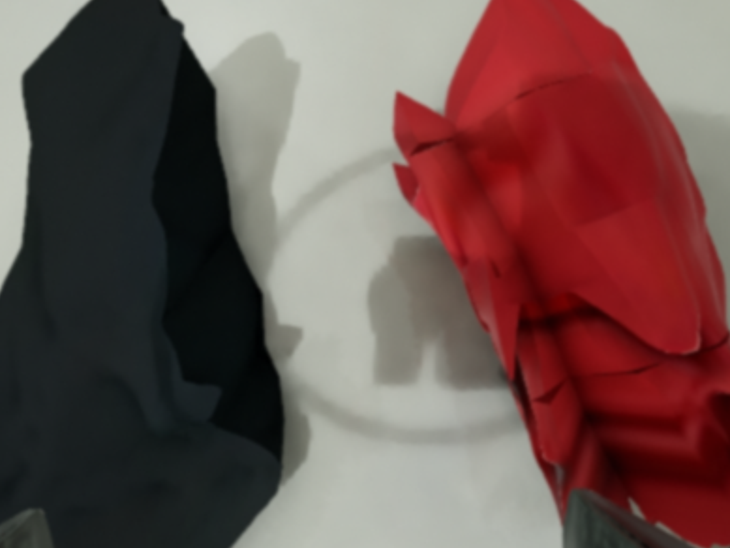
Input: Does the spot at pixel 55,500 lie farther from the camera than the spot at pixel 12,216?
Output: No.
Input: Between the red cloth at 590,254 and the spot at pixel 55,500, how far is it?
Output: 247 mm.
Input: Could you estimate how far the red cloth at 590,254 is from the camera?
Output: 202 mm.
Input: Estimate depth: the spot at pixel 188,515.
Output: 231 mm.
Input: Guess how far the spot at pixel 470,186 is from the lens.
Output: 232 mm.
